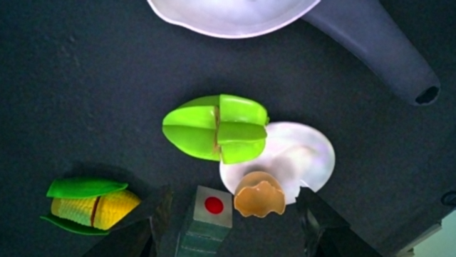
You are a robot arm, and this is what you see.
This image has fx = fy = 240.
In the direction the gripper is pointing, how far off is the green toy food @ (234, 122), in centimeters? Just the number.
4.3
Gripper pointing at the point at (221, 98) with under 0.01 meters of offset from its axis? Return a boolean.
False
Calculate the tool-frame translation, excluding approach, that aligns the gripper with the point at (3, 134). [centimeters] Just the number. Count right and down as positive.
[-19.3, 1.6]
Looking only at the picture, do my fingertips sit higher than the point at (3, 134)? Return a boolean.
False
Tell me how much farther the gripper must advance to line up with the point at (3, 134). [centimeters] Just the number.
8.1
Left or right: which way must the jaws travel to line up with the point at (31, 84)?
left
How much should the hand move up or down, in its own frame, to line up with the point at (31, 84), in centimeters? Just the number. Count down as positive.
-3.0
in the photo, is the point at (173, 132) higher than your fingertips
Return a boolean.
True
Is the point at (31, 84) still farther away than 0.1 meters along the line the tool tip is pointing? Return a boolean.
False
